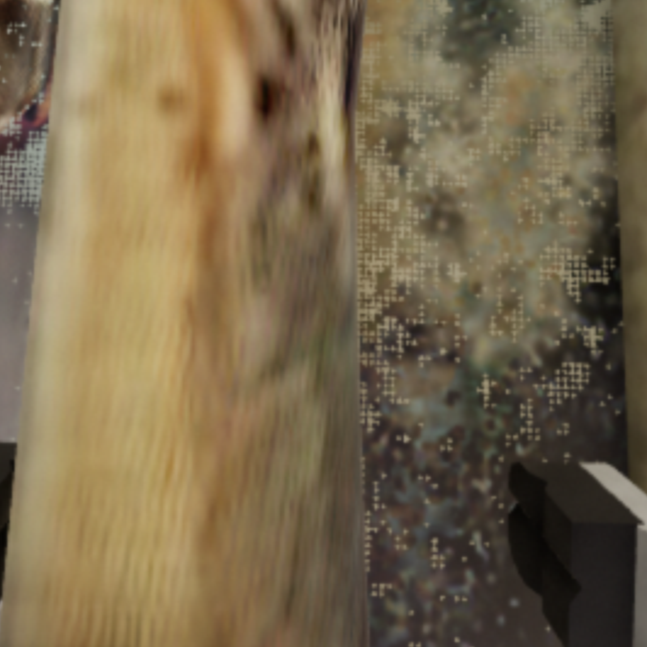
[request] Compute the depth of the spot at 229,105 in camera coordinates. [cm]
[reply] 4.7 cm
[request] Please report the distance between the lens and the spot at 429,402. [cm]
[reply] 16.6 cm
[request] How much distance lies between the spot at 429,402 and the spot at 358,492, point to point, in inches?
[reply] 3.4 in
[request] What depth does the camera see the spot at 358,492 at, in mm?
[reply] 85 mm
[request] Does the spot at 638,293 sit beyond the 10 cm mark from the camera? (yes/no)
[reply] yes
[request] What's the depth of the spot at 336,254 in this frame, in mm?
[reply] 71 mm
